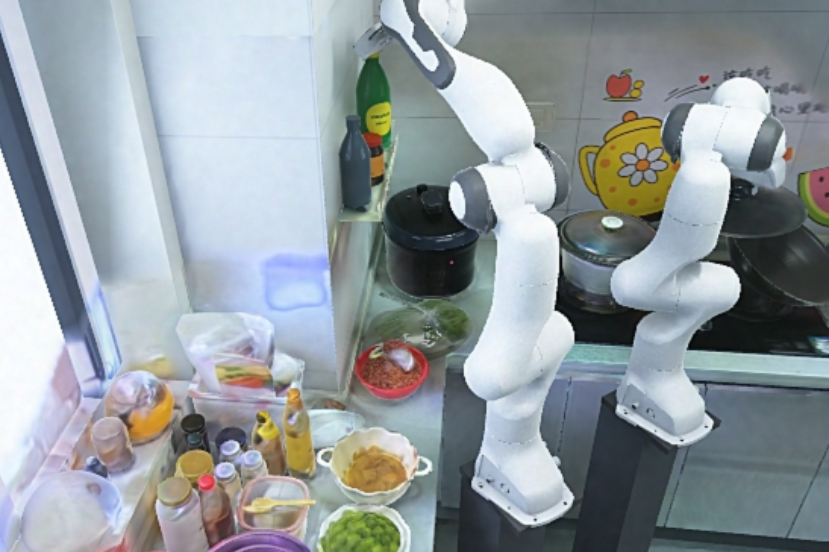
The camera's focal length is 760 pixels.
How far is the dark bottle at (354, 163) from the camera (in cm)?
168.5
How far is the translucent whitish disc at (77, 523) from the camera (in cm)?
149.3
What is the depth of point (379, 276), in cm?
233.4
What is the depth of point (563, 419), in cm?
213.8
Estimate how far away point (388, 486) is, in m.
1.627
